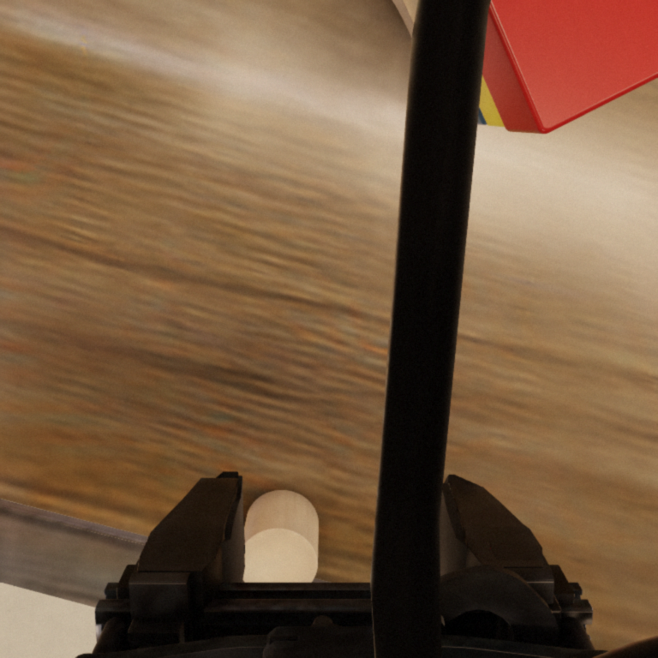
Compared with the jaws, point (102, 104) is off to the left.
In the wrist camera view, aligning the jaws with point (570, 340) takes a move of 87mm right and 24mm up.
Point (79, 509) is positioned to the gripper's left.
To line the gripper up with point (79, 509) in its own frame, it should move 103mm left and 45mm down.
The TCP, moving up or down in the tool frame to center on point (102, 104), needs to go 109mm up.
